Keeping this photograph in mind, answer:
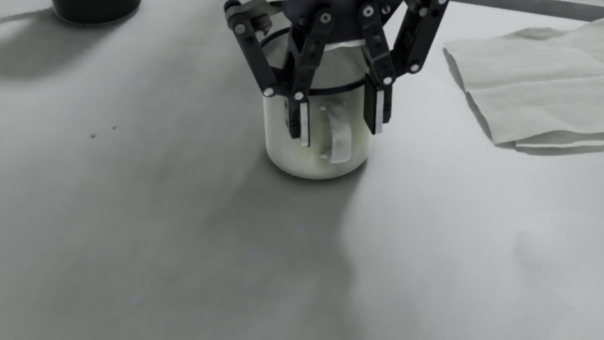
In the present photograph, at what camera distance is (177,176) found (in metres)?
0.592

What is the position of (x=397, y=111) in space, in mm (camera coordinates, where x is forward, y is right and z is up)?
(649, 78, 47)

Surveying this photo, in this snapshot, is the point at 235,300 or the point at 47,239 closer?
the point at 235,300

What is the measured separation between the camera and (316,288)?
0.503m

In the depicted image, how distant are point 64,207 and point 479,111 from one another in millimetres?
332

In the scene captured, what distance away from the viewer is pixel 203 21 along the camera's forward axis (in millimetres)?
773

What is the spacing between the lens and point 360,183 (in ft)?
1.906

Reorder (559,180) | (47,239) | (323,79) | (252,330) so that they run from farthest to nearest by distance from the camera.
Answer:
1. (323,79)
2. (559,180)
3. (47,239)
4. (252,330)

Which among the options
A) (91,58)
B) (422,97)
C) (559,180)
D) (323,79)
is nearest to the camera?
(559,180)

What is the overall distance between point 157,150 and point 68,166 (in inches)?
2.65

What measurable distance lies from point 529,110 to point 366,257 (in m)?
0.207

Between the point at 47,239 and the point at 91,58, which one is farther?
the point at 91,58

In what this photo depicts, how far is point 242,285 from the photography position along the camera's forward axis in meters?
0.507

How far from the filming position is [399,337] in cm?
47.2

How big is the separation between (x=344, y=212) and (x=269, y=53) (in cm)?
12.7

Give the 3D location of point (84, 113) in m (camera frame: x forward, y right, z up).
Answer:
(0.657, -0.179, 0.047)

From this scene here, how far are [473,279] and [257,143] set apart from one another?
0.205 metres

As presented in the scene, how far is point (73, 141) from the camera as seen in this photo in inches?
24.73

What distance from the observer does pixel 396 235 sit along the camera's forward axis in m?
0.539

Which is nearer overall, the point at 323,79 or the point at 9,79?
the point at 323,79

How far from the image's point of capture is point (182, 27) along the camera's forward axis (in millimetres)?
764

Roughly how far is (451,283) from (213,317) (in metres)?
0.150

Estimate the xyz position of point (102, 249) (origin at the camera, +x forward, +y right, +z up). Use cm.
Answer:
(53.5, -13.3, -5.3)
